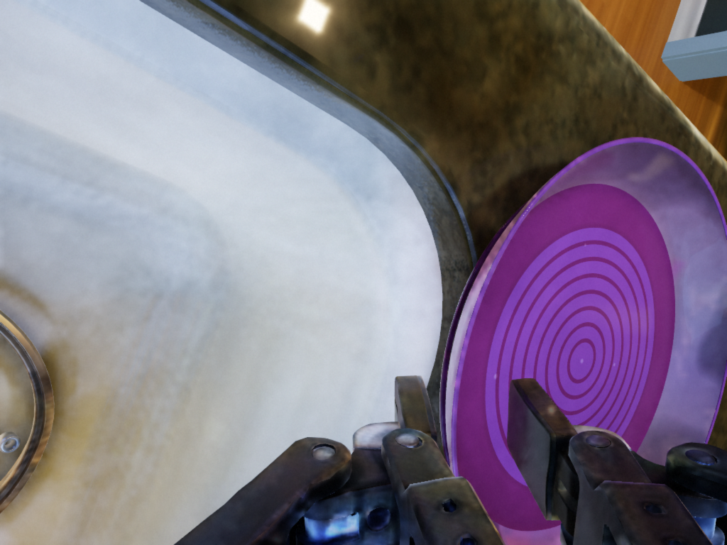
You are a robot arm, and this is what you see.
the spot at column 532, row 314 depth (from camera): 22.0 cm
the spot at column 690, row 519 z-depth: 8.9 cm
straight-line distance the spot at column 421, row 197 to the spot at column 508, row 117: 4.2 cm
